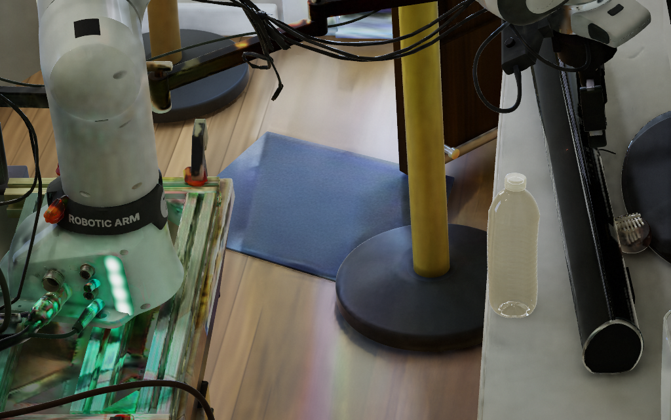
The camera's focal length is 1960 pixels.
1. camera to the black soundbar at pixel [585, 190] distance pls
~2.58 m
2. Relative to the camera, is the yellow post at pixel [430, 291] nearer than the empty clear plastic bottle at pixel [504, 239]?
no
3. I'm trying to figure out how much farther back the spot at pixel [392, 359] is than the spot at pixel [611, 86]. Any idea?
~0.49 m
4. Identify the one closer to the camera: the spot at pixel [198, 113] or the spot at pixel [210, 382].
the spot at pixel [210, 382]
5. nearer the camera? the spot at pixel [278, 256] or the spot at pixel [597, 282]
the spot at pixel [597, 282]
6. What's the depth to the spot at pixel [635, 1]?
~2.34 m
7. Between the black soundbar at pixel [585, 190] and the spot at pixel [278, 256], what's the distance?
~1.23 m
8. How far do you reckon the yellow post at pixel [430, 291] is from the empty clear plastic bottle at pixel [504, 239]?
~1.09 m
